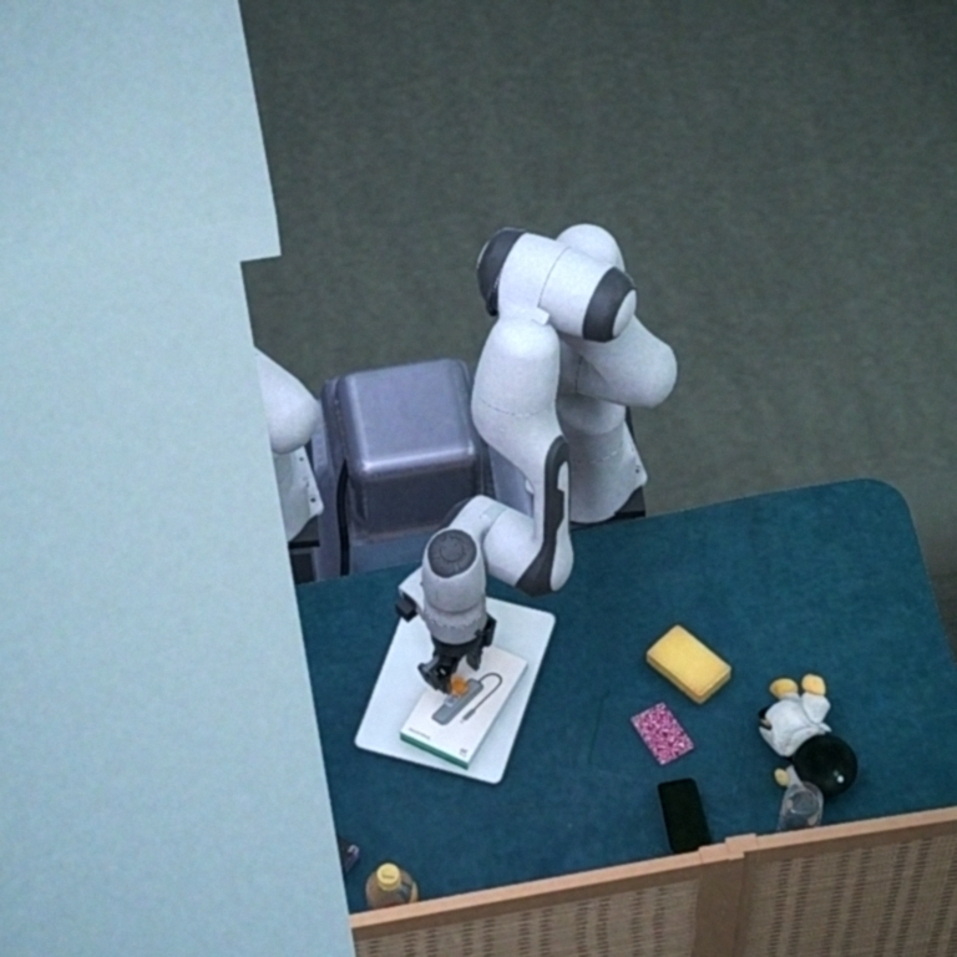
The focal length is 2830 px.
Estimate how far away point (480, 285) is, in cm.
375.9
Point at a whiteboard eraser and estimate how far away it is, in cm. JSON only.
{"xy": [672, 800], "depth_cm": 403.6}
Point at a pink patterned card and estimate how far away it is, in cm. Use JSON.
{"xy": [649, 725], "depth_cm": 412.9}
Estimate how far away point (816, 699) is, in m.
4.049
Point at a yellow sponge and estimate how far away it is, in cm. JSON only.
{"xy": [684, 654], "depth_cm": 416.3}
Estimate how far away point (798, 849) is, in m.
2.927
